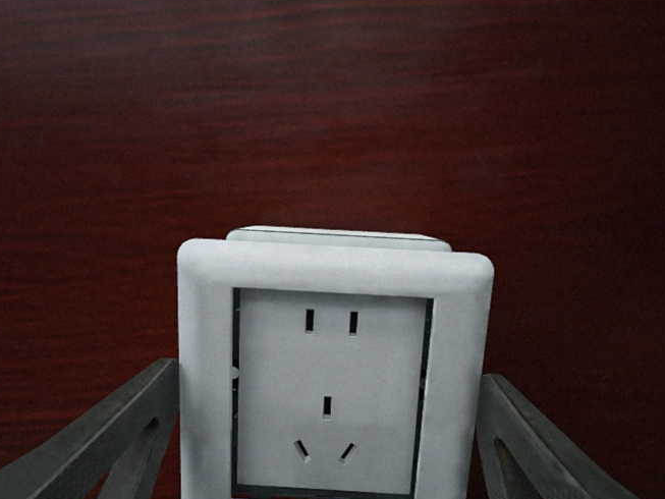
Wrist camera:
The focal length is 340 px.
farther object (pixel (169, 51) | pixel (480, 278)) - pixel (169, 51)
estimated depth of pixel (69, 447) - 6 cm
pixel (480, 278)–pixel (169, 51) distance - 17 cm
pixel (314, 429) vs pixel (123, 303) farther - pixel (123, 303)
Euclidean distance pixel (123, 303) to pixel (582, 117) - 24 cm
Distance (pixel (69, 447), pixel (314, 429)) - 6 cm
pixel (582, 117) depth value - 16 cm
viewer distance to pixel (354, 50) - 16 cm
